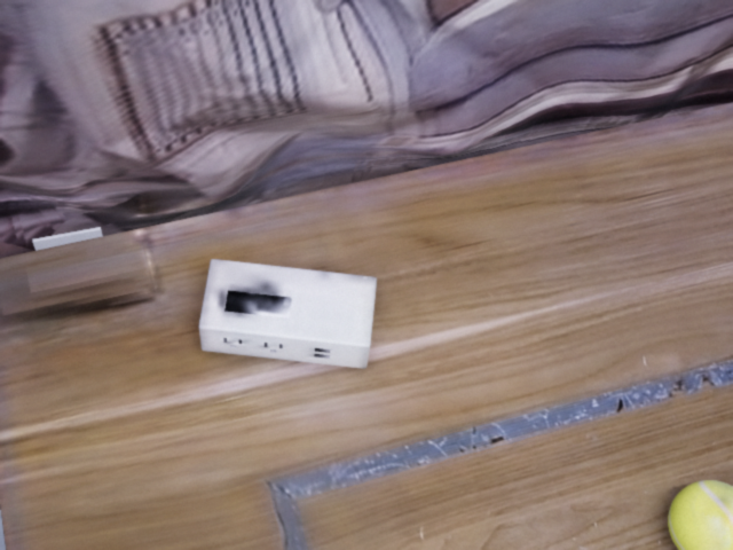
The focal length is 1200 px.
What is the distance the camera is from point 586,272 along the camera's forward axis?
3.574ft

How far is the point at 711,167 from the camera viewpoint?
1155 mm

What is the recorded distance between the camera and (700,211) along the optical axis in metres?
1.13

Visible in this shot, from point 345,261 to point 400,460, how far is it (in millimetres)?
192

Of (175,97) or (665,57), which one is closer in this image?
(175,97)

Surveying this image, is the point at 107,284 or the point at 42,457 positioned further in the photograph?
the point at 107,284

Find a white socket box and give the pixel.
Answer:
(297, 307)

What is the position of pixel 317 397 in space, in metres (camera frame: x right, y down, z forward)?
(-0.041, 0.103, 1.013)

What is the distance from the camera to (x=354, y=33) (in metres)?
0.96

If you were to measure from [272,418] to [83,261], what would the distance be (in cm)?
22.4

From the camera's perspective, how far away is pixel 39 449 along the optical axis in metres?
0.97

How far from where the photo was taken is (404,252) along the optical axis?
1.09 meters

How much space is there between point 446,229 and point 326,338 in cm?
18.1

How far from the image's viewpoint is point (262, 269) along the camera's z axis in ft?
3.33

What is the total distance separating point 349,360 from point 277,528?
0.501 feet

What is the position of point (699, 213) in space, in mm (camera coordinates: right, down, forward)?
(312, -57, 1128)

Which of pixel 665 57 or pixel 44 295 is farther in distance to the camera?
pixel 665 57

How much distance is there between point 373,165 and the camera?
3.927ft
